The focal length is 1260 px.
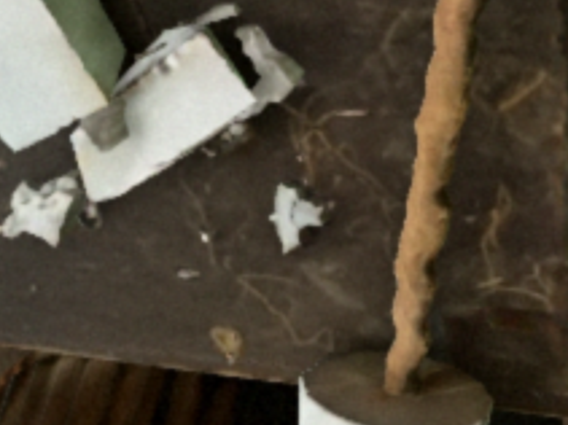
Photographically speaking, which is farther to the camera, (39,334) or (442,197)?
(39,334)

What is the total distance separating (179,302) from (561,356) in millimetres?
131

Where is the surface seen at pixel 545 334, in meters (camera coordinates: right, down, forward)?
(0.089, 0.042, 0.421)

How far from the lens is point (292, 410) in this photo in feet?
3.038

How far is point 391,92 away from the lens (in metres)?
0.396

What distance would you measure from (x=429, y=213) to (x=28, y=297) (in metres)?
0.144

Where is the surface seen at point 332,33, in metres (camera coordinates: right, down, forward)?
(0.015, -0.055, 0.391)

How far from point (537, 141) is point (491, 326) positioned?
0.067 metres

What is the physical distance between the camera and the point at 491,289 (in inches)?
16.41

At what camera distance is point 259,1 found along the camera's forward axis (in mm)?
390

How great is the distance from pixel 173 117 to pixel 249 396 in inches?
21.07

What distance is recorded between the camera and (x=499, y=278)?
41.5cm

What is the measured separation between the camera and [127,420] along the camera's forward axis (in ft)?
2.748

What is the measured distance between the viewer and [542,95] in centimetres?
39.2

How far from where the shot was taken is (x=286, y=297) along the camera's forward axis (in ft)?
1.391
